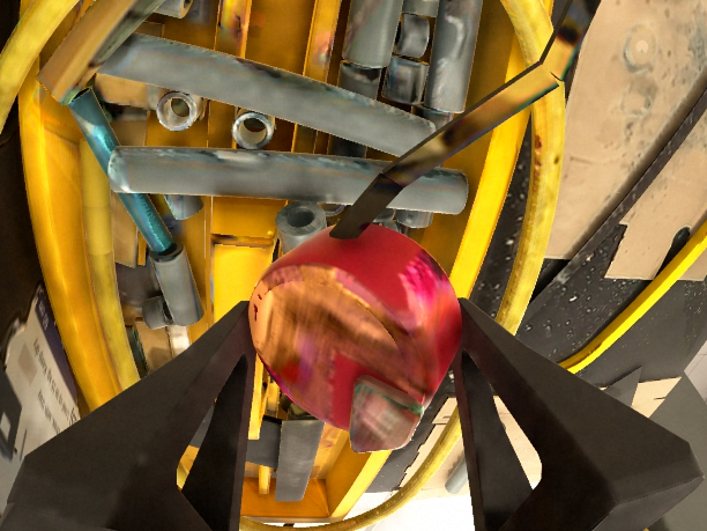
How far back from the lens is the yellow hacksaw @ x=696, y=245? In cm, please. 25.4 cm
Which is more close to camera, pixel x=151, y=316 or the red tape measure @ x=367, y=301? the red tape measure @ x=367, y=301
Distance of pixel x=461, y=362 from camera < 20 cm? yep
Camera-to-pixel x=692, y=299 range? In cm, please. 31.3 cm
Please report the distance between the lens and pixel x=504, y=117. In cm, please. 7.1 cm
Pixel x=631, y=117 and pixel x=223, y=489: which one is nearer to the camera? pixel x=223, y=489
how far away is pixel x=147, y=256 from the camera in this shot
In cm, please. 21.7 cm
